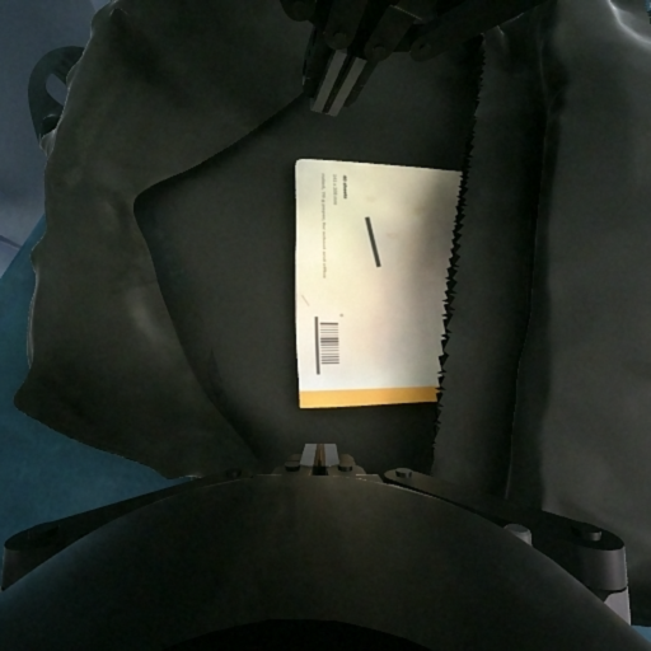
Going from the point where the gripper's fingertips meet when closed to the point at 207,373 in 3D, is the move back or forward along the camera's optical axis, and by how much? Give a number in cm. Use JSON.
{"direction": "forward", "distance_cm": 4.1}

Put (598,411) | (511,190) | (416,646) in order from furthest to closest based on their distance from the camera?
(511,190), (598,411), (416,646)

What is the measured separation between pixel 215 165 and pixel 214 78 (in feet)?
0.148

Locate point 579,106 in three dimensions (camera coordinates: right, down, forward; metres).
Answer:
(0.107, -0.093, 0.148)

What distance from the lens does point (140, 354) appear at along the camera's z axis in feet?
0.533

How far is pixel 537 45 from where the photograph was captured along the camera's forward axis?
0.580 feet

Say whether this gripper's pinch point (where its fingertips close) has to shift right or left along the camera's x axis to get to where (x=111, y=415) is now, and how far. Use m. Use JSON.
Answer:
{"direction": "left", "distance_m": 0.087}

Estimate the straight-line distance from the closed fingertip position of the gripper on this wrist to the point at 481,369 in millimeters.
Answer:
84

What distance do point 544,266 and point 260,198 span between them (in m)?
0.152

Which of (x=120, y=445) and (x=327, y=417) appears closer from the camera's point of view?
(x=120, y=445)

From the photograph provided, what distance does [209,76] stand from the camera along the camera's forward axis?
192 millimetres

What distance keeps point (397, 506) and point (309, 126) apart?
0.235m

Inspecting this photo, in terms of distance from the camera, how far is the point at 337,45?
14.1cm

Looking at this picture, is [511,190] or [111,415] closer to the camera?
[111,415]

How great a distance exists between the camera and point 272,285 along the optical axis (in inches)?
7.99

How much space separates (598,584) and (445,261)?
0.172 m

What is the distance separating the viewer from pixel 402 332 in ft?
0.666

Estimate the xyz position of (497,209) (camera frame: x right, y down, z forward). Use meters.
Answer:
(0.082, -0.056, 0.167)

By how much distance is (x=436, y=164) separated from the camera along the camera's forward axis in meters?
0.226

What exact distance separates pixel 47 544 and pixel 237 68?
0.758 ft

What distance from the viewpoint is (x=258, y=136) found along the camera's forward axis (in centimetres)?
21.0

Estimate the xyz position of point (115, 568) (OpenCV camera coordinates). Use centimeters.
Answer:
(-1.2, 1.3, 1.9)

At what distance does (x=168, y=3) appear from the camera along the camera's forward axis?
17.9 cm

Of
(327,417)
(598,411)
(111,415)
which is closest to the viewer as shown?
(598,411)

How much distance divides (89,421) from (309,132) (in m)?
0.195

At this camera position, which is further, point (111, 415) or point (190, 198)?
point (190, 198)

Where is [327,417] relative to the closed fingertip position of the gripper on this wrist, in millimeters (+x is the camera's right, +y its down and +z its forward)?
(3, -11, 48)
